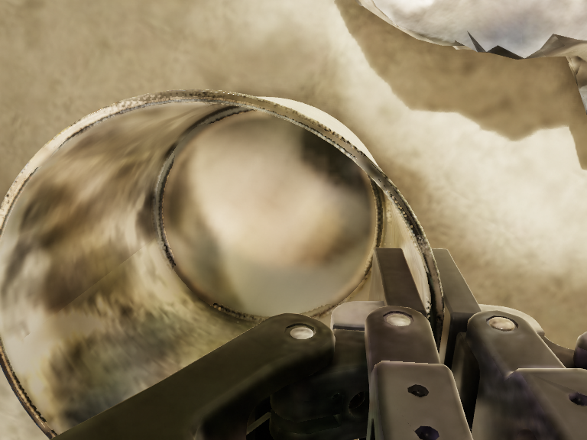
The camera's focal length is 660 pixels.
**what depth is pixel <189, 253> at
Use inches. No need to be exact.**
I'd estimate 9 in.

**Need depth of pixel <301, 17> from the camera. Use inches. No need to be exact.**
I'd say 8 in.

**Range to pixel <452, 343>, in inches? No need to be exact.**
5 in.

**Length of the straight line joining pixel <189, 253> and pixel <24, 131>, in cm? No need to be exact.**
That's roughly 7 cm.

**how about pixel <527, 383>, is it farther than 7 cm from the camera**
Yes

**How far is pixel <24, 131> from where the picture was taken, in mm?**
236 mm.

